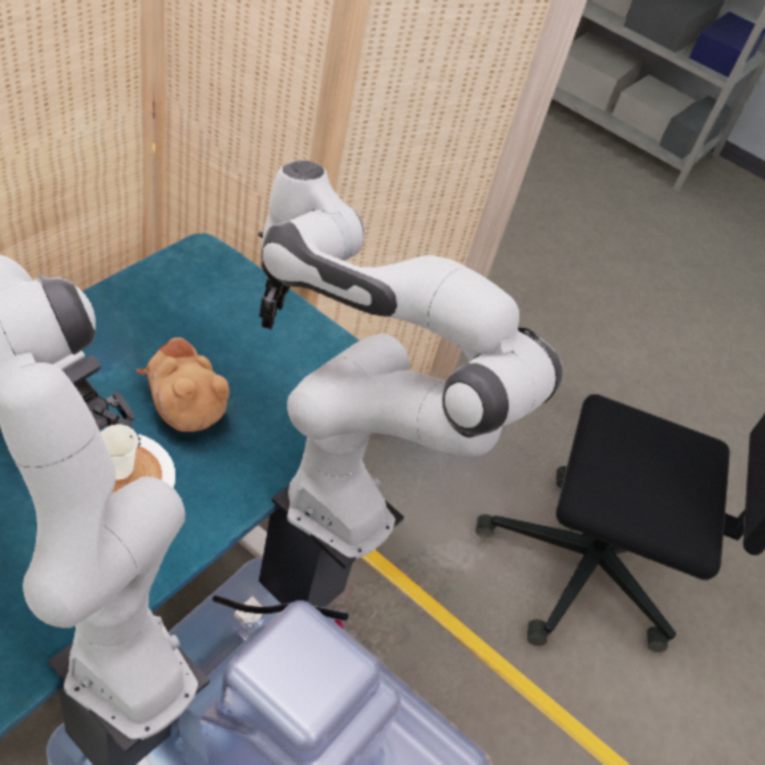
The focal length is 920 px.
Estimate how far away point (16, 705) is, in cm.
146.6
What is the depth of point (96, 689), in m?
1.481
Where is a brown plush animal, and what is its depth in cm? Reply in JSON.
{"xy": [178, 363], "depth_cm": 186.8}
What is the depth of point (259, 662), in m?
1.559
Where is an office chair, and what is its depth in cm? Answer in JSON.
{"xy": [680, 469], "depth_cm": 243.0}
